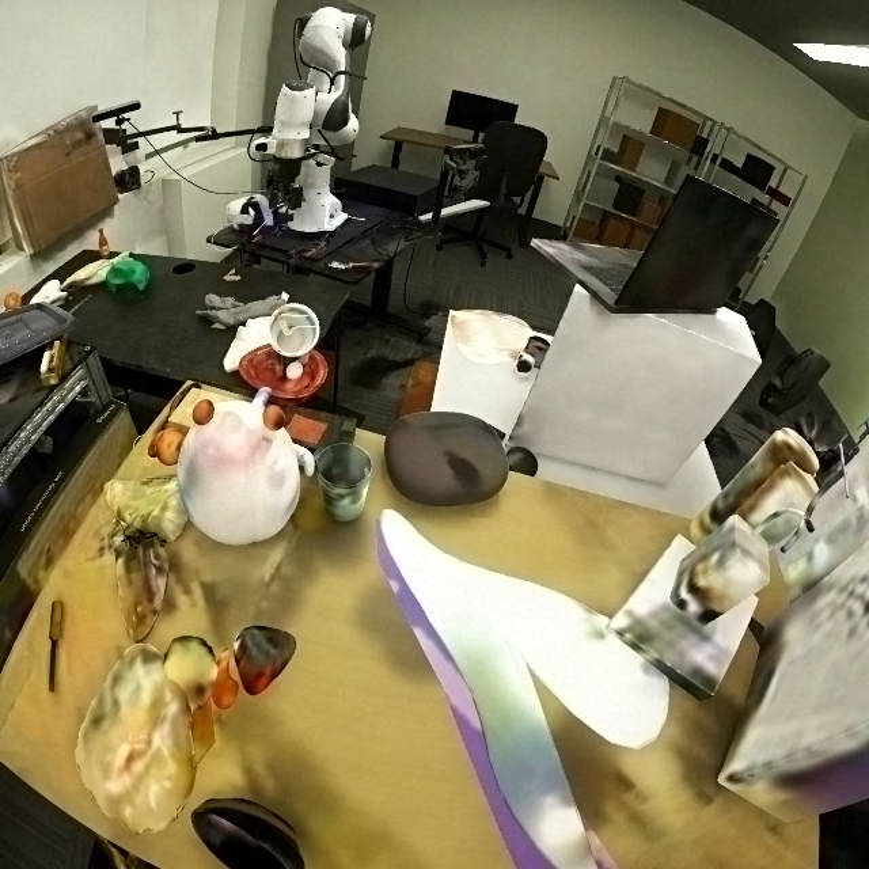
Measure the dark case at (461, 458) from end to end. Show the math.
Real size ≈ 19.9 cm
Opposite edges: (385, 458), (507, 458)
Size in pixels = 507 − 385 = 122 px
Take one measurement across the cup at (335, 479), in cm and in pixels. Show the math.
Real size ≈ 7.1 cm
Opposite edges: (317, 475), (367, 487)
Size in pixels = √((367 − 317)² + (487 − 475)²) = 51 px
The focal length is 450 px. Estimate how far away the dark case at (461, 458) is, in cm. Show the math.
Depth = focal length × real size / size in pixels = 450 × 19.9 / 122 = 73.4 cm
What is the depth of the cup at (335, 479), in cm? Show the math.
Depth = focal length × real size / size in pixels = 450 × 7.1 / 51 = 62.6 cm
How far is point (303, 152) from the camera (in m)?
0.85
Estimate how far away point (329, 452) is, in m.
0.62
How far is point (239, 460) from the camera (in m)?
0.48
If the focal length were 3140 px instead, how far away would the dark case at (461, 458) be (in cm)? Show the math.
Depth = focal length × real size / size in pixels = 3140 × 19.9 / 122 = 512.2 cm
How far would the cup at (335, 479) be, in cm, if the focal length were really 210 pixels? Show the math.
Depth = focal length × real size / size in pixels = 210 × 7.1 / 51 = 29.2 cm
